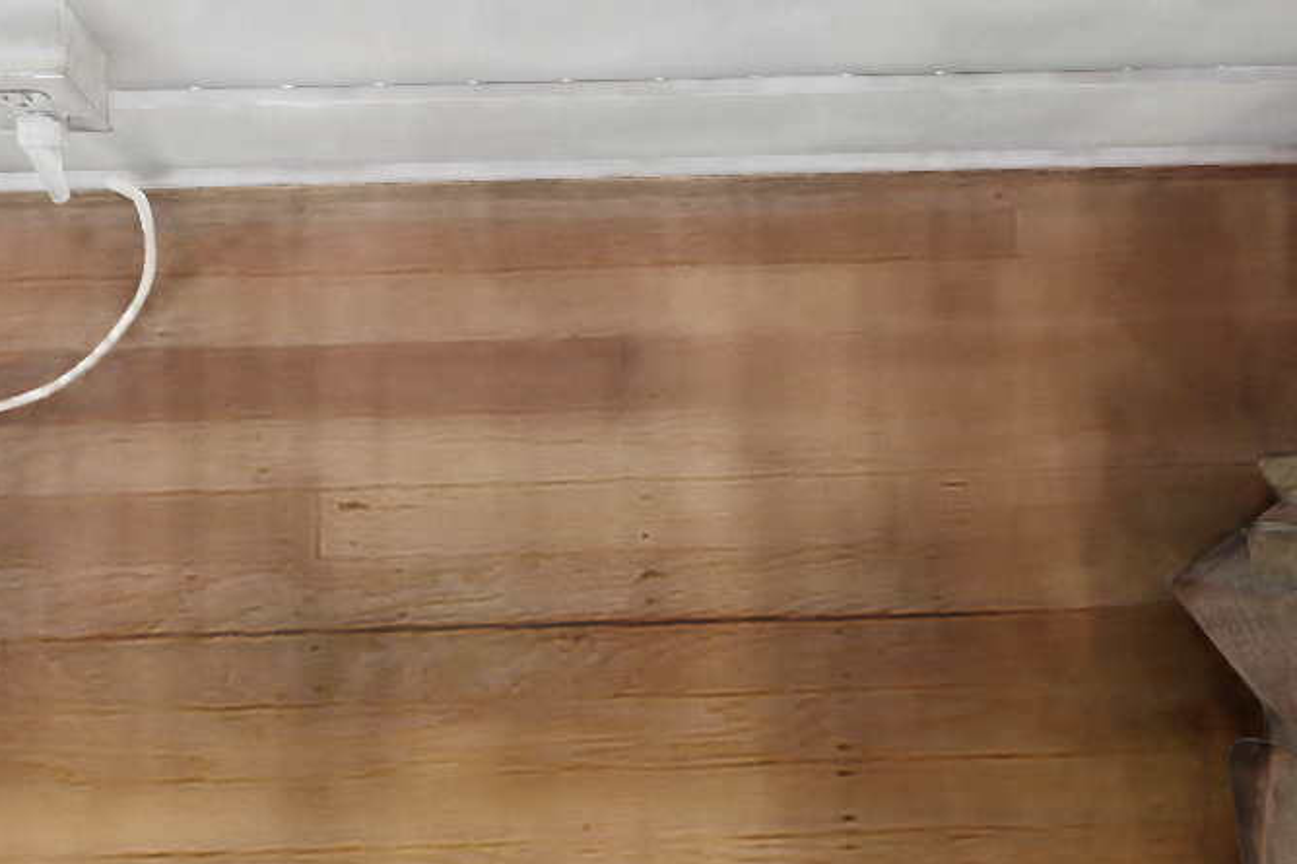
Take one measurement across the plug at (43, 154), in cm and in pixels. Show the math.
True span ≈ 3.9 cm
Edge pixels: (43, 116), (43, 185)
Span in the image = 185 - 116 = 69 px
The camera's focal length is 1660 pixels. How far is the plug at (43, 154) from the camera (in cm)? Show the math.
Depth = focal length * true span / span in the image = 1660 * 3.9 / 69 = 93.8 cm
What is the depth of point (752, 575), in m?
1.220
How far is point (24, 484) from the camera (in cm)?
120.6
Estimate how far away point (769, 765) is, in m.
1.217
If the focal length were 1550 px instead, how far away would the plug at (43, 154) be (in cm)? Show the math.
Depth = focal length * true span / span in the image = 1550 * 3.9 / 69 = 87.6 cm
